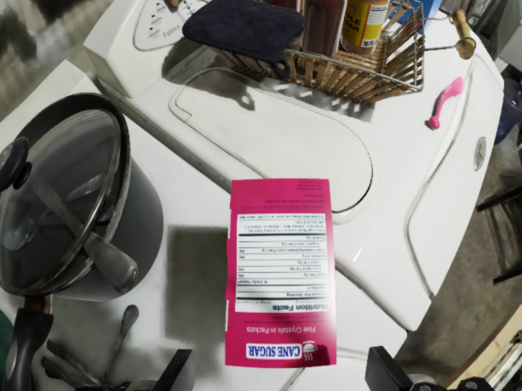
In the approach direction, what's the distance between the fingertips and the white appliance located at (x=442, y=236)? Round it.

The white appliance located at (x=442, y=236): 24 centimetres.

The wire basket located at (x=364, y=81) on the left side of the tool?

No.

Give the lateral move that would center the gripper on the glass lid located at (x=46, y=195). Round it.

Should be 16 centimetres to the left.

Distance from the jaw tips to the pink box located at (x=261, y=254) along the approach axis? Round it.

4 centimetres in the pointing direction.

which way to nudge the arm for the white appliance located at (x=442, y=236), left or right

My answer: right.

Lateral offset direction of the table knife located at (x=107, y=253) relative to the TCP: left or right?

Left, as far as I can tell.

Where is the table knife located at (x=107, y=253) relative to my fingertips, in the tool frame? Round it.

The gripper should go 11 centimetres to the left, 4 centimetres up and 2 centimetres forward.

